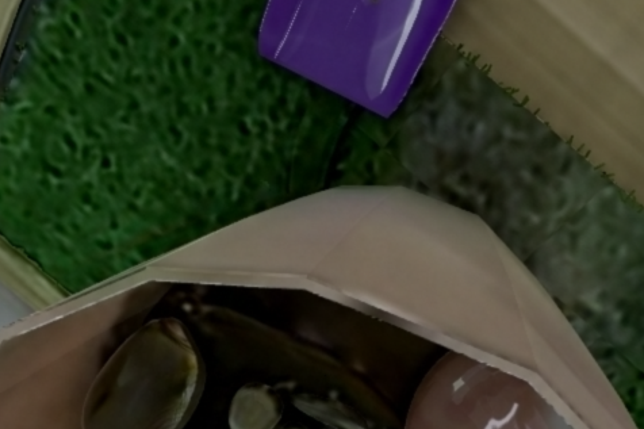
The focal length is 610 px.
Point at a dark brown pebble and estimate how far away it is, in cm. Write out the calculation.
Position in the image: (171, 367)
Opposite edges: (109, 359), (183, 425)
Span in pixels = √((183 − 109)² + (425 − 359)²) = 99 px
Physical span ≈ 3.5 cm
Depth = focal length × physical span / span in pixels = 610 × 3.5 / 99 = 21.6 cm
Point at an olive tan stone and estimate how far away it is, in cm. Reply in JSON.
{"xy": [260, 409], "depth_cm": 20.8}
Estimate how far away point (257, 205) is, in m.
0.301
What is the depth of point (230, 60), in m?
0.278
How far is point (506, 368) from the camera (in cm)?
10.8
